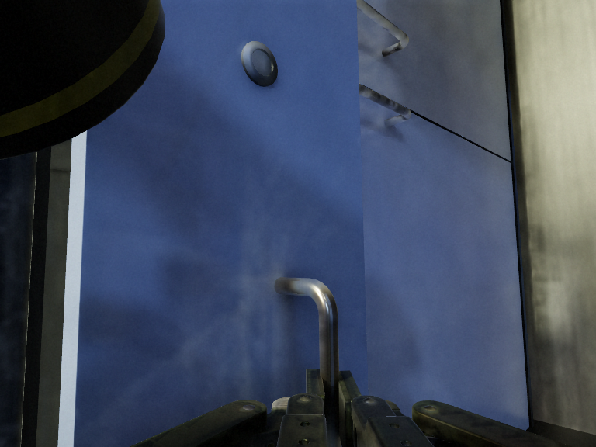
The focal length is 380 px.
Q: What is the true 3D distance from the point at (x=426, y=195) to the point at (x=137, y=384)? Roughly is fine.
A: 15 inches
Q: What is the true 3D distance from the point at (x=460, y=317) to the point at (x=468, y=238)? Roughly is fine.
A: 4 inches
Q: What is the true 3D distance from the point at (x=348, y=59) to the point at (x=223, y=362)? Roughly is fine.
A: 7 inches
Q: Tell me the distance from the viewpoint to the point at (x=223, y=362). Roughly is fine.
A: 6 inches
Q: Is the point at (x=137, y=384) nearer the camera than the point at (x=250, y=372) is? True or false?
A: true
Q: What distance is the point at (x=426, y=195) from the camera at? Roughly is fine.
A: 18 inches
